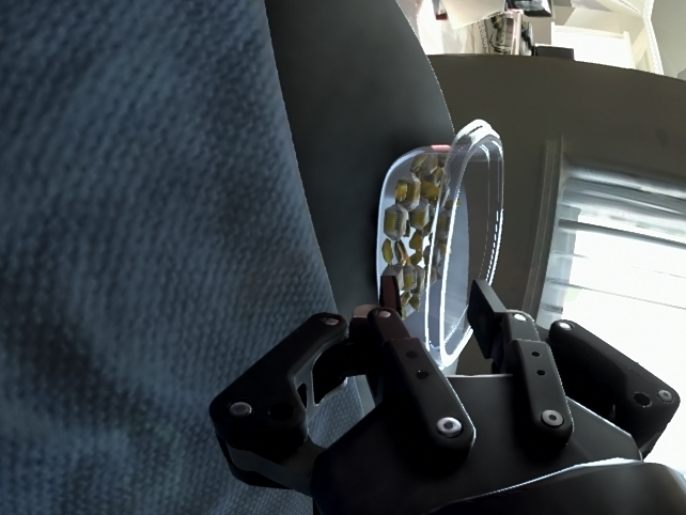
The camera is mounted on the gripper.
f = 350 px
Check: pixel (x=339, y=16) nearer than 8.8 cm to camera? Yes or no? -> No.
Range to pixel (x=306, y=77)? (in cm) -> 14.0
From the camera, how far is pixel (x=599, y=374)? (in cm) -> 9.0
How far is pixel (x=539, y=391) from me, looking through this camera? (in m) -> 0.074
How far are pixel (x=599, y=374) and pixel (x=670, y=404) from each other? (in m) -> 0.029
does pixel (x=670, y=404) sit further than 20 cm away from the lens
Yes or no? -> No.
